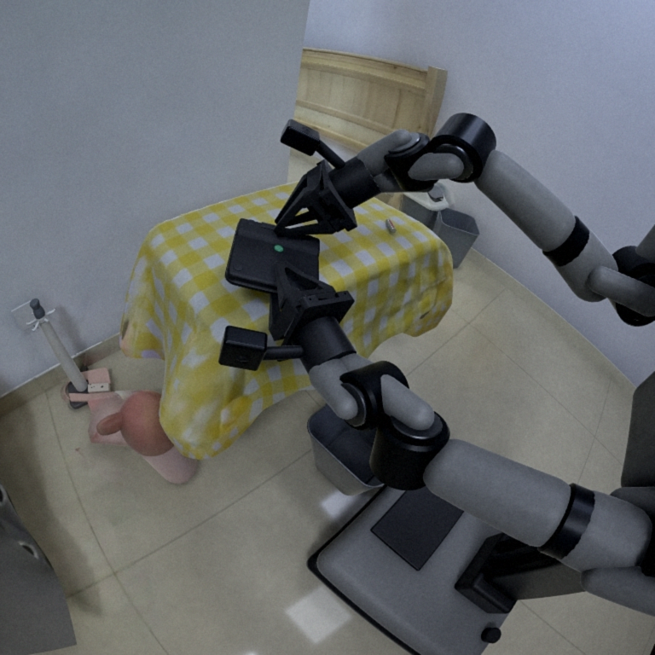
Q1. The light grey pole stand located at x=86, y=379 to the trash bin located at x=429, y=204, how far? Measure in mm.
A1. 1725

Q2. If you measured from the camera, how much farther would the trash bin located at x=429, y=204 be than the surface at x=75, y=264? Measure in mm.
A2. 865

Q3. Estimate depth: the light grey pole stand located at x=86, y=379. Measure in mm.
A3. 913

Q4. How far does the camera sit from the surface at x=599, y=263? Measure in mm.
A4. 283

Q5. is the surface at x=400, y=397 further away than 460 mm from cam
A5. no

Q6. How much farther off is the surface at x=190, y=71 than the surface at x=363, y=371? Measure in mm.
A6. 336

